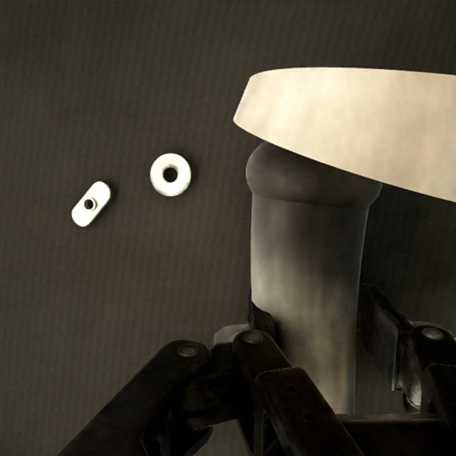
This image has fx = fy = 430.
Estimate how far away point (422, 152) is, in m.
0.08
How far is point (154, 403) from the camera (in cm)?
9.5
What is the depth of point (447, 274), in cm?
18.3
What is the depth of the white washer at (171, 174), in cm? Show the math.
Actual size ≈ 1.9 cm
Opposite edges: (171, 153), (171, 196)
Size in pixels = 196 - 153 = 43 px
Distance from the camera = focal length × actual size / size in pixels = 430 × 1.9 / 43 = 19.0 cm
